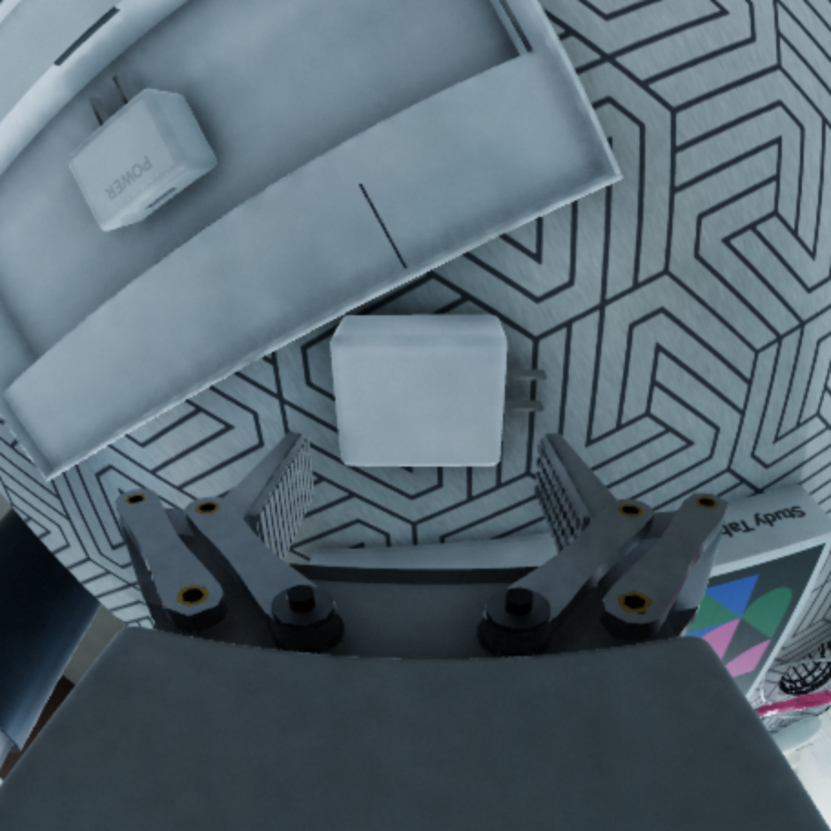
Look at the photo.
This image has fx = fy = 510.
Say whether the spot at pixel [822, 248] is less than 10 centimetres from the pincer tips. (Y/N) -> N
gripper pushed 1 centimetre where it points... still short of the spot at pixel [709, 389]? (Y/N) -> Y
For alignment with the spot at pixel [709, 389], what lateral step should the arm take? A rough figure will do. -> right by 12 centimetres
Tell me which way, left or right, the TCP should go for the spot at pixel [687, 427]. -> right
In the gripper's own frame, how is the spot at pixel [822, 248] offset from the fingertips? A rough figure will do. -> right by 17 centimetres, then up by 8 centimetres, then forward by 1 centimetre
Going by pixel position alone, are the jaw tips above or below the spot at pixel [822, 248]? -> below
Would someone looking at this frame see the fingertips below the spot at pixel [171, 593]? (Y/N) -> N
